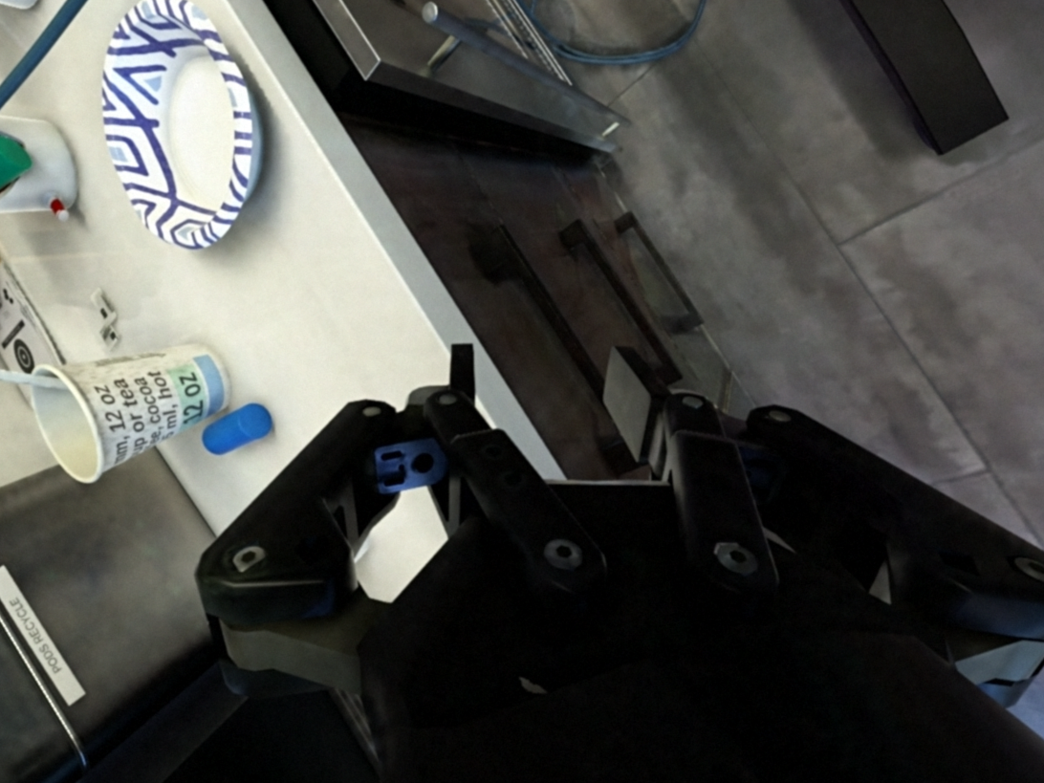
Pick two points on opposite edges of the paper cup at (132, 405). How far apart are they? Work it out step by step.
True size ≈ 7.4 cm
Edges: (126, 354), (139, 453)
Size in pixels = √((139 − 126)² + (453 − 354)²) = 100 px
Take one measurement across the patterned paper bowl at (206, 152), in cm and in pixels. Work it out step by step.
True size ≈ 14.7 cm
Edges: (127, 12), (229, 227)
Size in pixels = √((229 − 127)² + (227 − 12)²) = 238 px
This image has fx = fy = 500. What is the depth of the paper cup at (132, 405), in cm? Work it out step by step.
Distance = focal length × true size ÷ size in pixels = 500 × 7.4 ÷ 100 = 37.0 cm
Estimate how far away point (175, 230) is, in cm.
34.5
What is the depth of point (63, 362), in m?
0.58
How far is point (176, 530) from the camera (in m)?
0.49
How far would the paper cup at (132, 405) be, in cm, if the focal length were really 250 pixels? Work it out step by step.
Distance = focal length × true size ÷ size in pixels = 250 × 7.4 ÷ 100 = 18.5 cm
